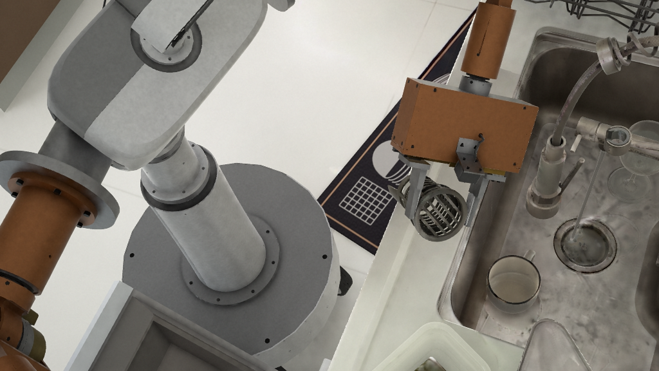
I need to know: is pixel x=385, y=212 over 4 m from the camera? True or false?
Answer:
False.
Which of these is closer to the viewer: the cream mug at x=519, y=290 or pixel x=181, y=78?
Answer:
pixel x=181, y=78
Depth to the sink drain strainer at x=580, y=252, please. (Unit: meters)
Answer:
1.44
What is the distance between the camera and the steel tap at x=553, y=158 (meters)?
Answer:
0.94
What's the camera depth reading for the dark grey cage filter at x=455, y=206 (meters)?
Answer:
0.91
